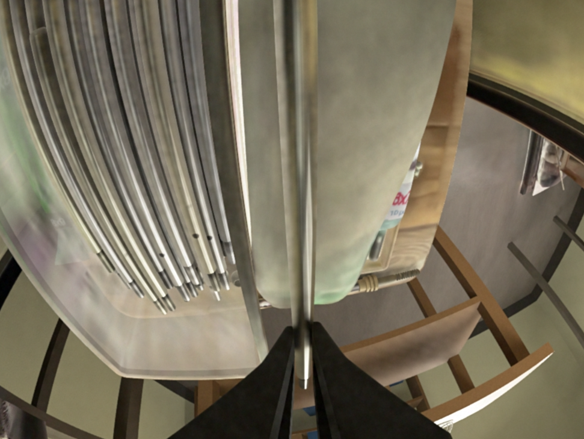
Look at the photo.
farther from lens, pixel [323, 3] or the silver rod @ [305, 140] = Pixel [323, 3]
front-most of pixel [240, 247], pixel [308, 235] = Pixel [308, 235]
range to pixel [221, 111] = 6.5 cm
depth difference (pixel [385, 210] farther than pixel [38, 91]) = 7.8 cm
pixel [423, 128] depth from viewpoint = 12.5 cm
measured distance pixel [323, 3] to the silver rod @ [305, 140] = 7.0 cm
